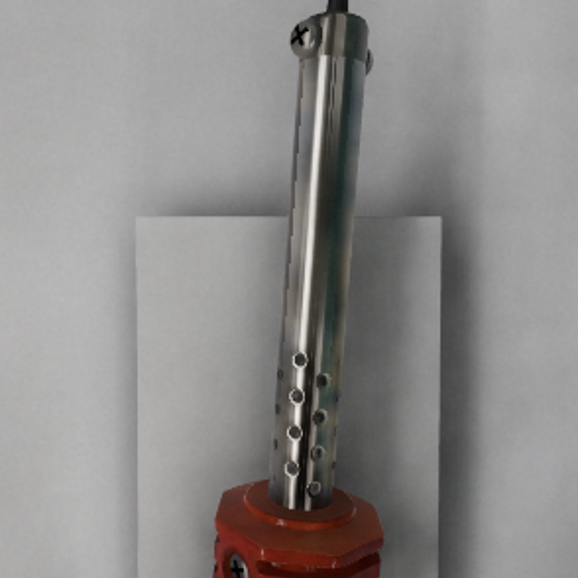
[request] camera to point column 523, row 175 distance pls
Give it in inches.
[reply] 5.0 inches
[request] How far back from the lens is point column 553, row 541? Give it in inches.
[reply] 5.0 inches
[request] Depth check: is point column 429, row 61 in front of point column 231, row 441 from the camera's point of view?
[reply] no
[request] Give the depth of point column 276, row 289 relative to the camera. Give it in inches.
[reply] 4.1 inches
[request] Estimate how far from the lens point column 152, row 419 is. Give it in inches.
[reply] 4.0 inches
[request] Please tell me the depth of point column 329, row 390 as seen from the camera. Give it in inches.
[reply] 3.4 inches
